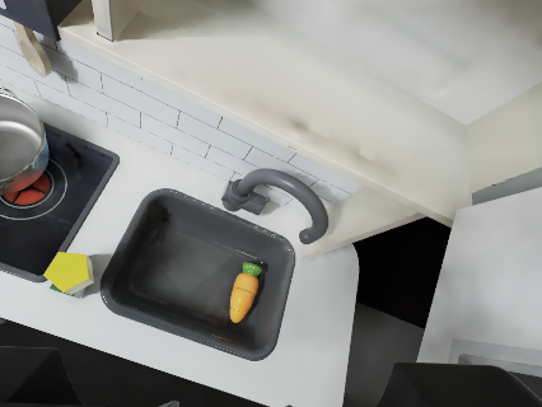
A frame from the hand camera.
(1) closer one? the orange carrot at pixel 242,289 / the wooden spoon at pixel 34,48
Solution: the wooden spoon
(2) closer one? the tap spout at pixel 312,199 / the faucet at pixel 252,200
Solution: the tap spout
(3) closer one? the silver pot at pixel 8,149 / the yellow block at pixel 69,274
Solution: the yellow block
(4) Do you know how wide the yellow block at pixel 69,274 is, in mm? Say it as you would aloud.
Solution: forty-seven millimetres
